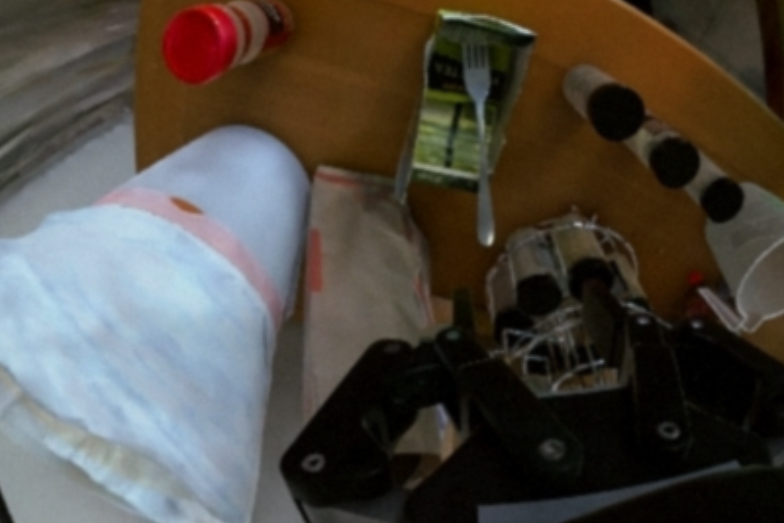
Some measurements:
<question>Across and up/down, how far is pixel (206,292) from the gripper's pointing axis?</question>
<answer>left: 17.4 cm, down: 1.3 cm</answer>
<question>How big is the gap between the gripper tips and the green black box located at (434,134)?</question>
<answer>20.5 cm</answer>
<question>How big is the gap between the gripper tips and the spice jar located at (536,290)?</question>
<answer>19.1 cm</answer>
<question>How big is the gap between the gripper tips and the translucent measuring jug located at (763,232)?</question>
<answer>32.6 cm</answer>
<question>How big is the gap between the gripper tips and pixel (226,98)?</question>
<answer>35.8 cm</answer>
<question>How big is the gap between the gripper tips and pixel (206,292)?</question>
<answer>17.7 cm</answer>
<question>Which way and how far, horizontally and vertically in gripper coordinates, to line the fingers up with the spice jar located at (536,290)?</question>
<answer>right: 4.5 cm, down: 7.0 cm</answer>
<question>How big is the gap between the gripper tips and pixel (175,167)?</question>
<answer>27.4 cm</answer>
